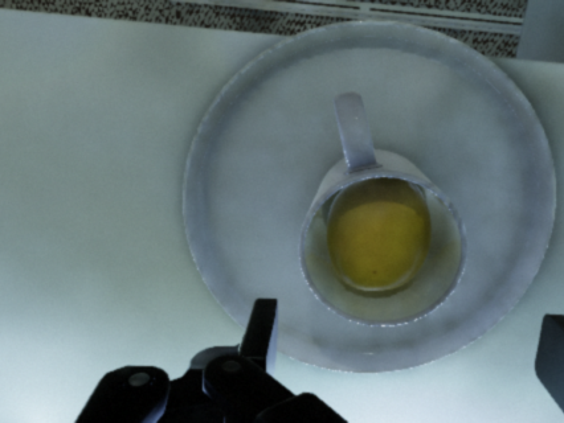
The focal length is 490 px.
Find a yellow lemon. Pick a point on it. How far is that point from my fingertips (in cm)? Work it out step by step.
Where the fingertips would meet: pixel (402, 313), depth ≈ 16.7 cm
Yellow lemon: pixel (360, 237), depth ≈ 27.6 cm
Ahead = object depth - fingertip depth = 27.6 - 16.7 = 10.9 cm
Right of the fingertips ≈ -0.6 cm
Down from the fingertips ≈ -2.0 cm
Straight-line distance = √(ahead² + right² + down²) = √(10.9² + (-0.6)² + (-2.0)²) = 11.1 cm
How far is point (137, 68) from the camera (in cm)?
34.4
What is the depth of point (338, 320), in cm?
39.4
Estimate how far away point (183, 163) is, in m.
0.365
